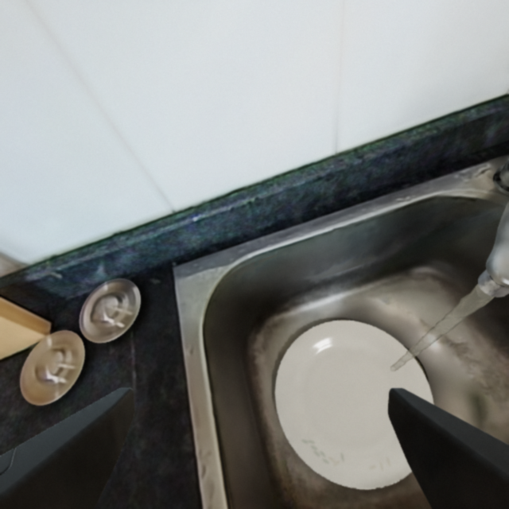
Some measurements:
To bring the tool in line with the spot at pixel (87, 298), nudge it left.
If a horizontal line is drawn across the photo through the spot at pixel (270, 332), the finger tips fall below it.
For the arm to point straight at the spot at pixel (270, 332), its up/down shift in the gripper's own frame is 13.4cm down.
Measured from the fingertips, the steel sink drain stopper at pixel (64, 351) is 36.0cm away.
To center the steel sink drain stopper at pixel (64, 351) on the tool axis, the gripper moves 23.7cm left and 10.9cm down.
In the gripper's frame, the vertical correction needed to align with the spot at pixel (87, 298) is 5.2cm down.
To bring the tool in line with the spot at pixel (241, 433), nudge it left.
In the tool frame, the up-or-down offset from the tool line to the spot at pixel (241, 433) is 18.7cm down.
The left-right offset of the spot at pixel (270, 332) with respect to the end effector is 2.3cm right.
